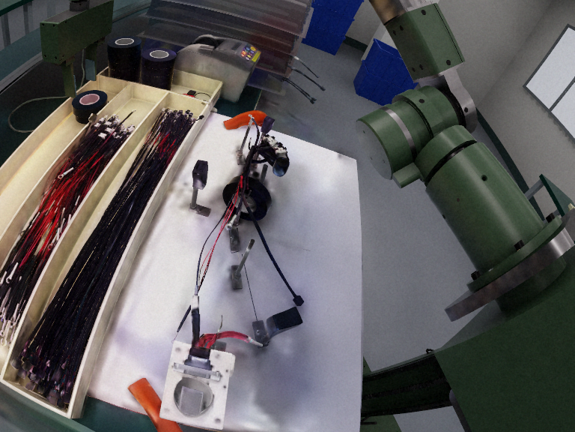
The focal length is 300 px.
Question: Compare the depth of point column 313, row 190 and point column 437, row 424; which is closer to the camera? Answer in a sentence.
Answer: The nearer to the camera, of point column 313, row 190 and point column 437, row 424, is point column 313, row 190.

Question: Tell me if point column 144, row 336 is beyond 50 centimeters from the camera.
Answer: no

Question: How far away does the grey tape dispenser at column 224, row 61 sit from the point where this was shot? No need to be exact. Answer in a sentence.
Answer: The grey tape dispenser at column 224, row 61 appears at a camera distance of 62 centimeters.

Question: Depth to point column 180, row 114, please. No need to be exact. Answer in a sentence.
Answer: From the viewpoint of this photo, point column 180, row 114 is 55 centimeters away.

